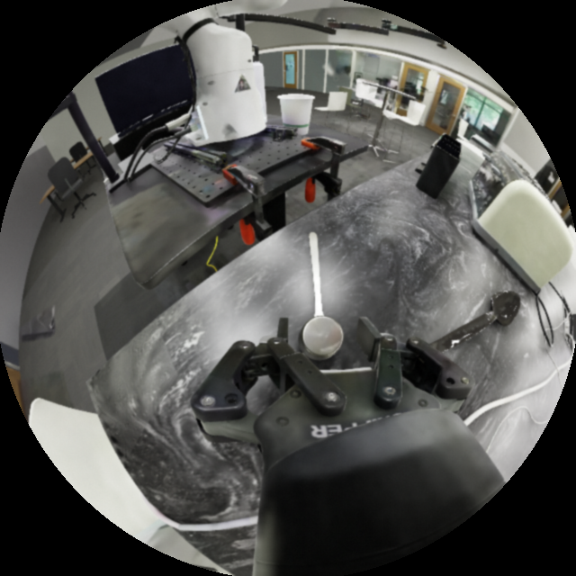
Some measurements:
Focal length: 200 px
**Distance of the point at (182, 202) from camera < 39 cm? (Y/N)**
Y

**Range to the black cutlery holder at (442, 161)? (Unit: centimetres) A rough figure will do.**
Approximately 25 cm

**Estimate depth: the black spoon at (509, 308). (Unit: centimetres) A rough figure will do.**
Approximately 19 cm

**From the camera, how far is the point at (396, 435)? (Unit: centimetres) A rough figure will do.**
Approximately 3 cm

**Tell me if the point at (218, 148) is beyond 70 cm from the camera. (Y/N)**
N

